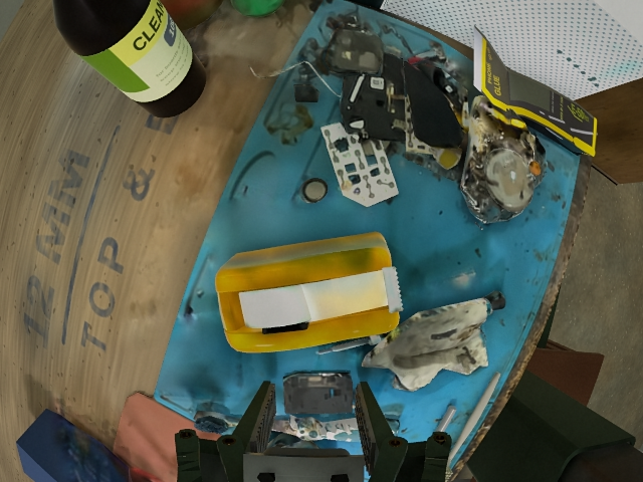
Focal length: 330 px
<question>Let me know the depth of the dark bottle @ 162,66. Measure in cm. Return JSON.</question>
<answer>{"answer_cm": 15.7}</answer>
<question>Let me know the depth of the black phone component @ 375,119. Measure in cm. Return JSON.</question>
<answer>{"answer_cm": 20.4}</answer>
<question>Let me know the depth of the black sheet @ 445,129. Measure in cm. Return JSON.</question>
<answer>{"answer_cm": 20.2}</answer>
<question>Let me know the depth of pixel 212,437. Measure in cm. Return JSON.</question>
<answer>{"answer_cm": 21.1}</answer>
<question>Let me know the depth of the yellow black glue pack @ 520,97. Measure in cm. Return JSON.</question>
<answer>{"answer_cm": 19.3}</answer>
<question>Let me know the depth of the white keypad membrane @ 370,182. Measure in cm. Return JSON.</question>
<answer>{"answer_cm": 20.8}</answer>
